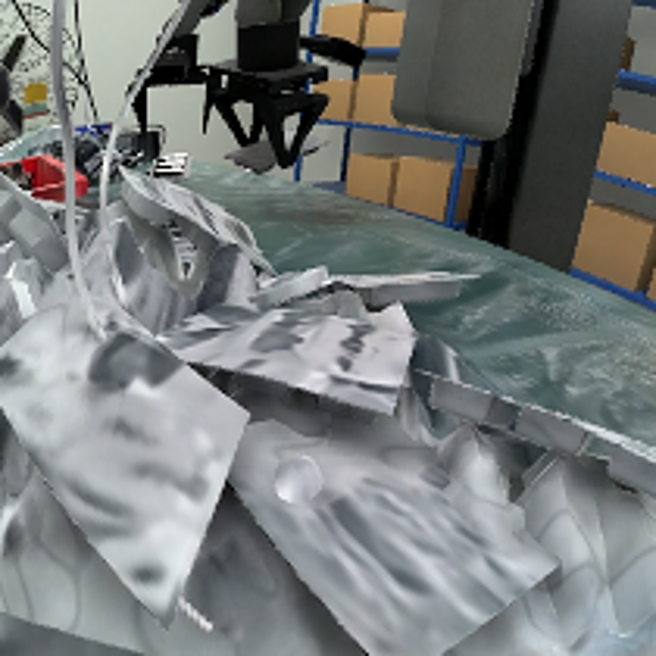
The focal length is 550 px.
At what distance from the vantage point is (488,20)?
1.591 feet

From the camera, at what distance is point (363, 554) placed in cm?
11.5

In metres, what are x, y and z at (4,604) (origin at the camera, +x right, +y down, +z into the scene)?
(-0.090, 0.064, 0.117)

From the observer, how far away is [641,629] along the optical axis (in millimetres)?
105

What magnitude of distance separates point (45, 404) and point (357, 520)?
0.090m

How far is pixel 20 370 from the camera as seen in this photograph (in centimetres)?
14.9

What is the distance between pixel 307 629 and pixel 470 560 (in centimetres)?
4.3

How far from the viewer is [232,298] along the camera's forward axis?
0.804ft

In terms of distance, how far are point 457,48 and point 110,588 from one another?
53.6 cm

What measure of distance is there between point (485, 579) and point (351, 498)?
4.0cm

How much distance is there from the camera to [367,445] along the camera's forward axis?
16.4cm

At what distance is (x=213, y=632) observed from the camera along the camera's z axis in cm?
10.8

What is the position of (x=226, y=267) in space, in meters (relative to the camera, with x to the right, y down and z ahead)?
(-0.045, -0.028, 0.247)

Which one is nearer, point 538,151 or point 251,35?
point 251,35

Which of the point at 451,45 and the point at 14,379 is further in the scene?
the point at 451,45

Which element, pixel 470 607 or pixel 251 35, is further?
pixel 251 35

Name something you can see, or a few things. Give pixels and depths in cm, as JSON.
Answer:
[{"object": "pack", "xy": [157, 417], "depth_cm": 13.7}]

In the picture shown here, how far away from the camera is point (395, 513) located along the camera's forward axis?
13.2 cm
